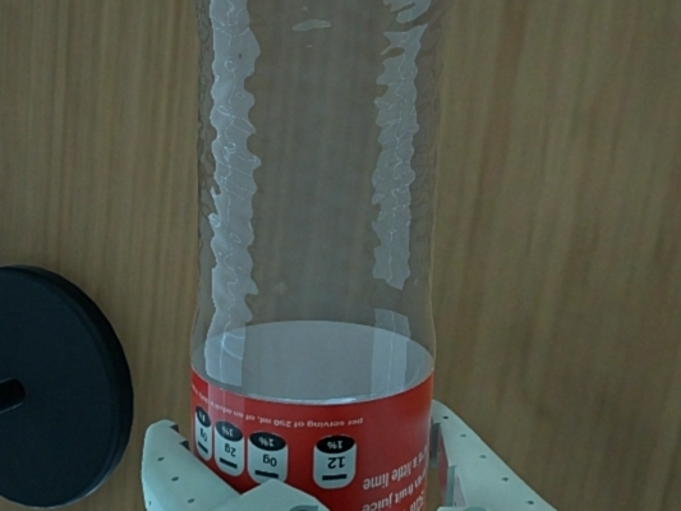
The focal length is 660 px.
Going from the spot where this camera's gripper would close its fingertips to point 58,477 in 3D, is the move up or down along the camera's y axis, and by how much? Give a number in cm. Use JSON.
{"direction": "down", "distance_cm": 6.0}

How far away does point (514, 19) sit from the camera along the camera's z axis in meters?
0.226

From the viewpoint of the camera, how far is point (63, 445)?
0.310 metres

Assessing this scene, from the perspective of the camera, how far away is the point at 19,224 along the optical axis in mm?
321

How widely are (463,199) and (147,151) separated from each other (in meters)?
0.140

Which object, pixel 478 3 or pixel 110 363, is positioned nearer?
pixel 478 3

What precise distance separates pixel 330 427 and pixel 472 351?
0.113 metres

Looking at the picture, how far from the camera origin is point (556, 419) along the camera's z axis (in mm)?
239

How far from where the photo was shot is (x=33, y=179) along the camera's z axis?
314 millimetres

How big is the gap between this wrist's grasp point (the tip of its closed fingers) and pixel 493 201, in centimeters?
8.9

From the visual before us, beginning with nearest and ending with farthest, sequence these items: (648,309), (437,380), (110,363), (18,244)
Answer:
(648,309), (437,380), (110,363), (18,244)

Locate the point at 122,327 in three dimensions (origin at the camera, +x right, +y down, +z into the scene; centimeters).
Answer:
(-10.1, 3.3, 30.6)

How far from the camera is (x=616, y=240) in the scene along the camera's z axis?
22.3 cm

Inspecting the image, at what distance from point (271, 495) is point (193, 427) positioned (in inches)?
1.81

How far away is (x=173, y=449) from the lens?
0.166 meters

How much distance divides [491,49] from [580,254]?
79mm

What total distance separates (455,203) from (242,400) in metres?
0.125

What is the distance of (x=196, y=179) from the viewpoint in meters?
0.281

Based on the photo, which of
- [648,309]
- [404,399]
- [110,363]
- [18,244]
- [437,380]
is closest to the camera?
[404,399]

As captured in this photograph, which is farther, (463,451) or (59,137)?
(59,137)

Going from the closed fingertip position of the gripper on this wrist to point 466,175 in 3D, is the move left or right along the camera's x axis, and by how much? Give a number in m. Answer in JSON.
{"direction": "right", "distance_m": 0.039}

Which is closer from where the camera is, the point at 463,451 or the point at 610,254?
the point at 463,451

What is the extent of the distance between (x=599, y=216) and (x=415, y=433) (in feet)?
0.365

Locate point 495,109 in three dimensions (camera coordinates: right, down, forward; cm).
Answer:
(5.5, -5.2, 23.2)

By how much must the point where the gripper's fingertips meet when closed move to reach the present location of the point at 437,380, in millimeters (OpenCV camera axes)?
(30, 4, 56)

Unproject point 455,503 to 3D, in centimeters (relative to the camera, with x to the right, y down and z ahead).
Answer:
(2.8, 6.0, 15.7)

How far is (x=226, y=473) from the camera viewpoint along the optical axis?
155mm
